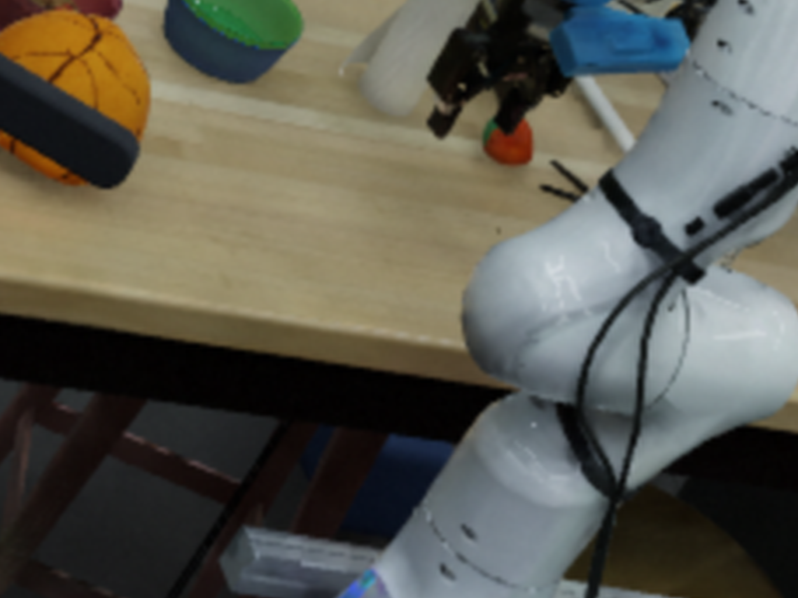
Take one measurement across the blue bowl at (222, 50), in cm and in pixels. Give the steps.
Physical size ≈ 9.8 cm
Edge pixels: (164, 16), (268, 68)
Apparent size = √((268 - 164)² + (68 - 16)²) = 116 px
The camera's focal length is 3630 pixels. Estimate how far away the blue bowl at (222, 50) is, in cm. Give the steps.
Depth = focal length × physical size / apparent size = 3630 × 9.8 / 116 = 306.7 cm
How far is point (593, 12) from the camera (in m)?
2.877
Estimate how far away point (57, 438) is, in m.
4.279
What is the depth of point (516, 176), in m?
3.147
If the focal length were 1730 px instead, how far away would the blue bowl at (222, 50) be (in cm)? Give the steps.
Depth = focal length × physical size / apparent size = 1730 × 9.8 / 116 = 146.2 cm
